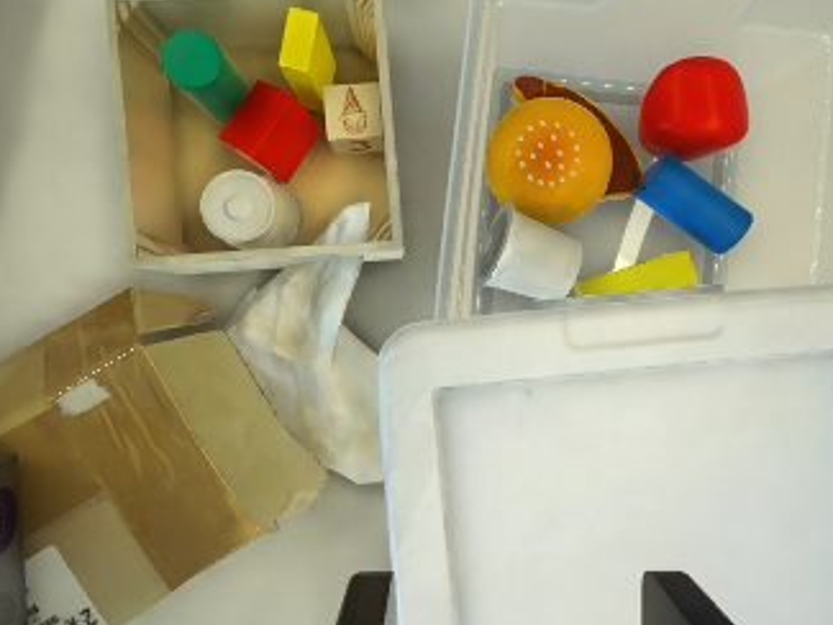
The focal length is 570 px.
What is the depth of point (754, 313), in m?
0.209
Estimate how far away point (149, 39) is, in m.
0.292
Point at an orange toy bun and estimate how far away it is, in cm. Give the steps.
Location: (539, 167)
Edge pixels: (492, 130), (607, 188)
Size in pixels = √((607 − 492)² + (188 − 130)²) = 129 px
Real size ≈ 7.2 cm
Distance = focal length × real size / size in pixels = 570 × 7.2 / 129 = 31.8 cm
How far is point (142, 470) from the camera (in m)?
0.283
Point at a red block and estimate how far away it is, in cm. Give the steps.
Location: (288, 124)
Edge pixels: (251, 162), (294, 97)
Size in pixels = √((294 − 251)² + (162 − 97)²) = 78 px
Real size ≈ 4.1 cm
Distance = focal length × real size / size in pixels = 570 × 4.1 / 78 = 30.0 cm
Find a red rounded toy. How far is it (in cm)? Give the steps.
Location: (688, 93)
Edge pixels: (693, 56), (693, 160)
Size in pixels = 160 − 56 = 104 px
Real size ≈ 5.3 cm
Distance = focal length × real size / size in pixels = 570 × 5.3 / 104 = 29.0 cm
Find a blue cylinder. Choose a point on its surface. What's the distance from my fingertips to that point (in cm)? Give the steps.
Where the fingertips would meet: at (515, 622), depth ≈ 9.2 cm
Blue cylinder: at (703, 221), depth ≈ 31.5 cm
Ahead = object depth − fingertip depth = 31.5 − 9.2 = 22.3 cm
Right of the fingertips ≈ 13.4 cm
Down from the fingertips ≈ -10.2 cm
Distance = √(ahead² + right² + down²) = √(22.3² + 13.4² + (-10.2)²) = 27.9 cm
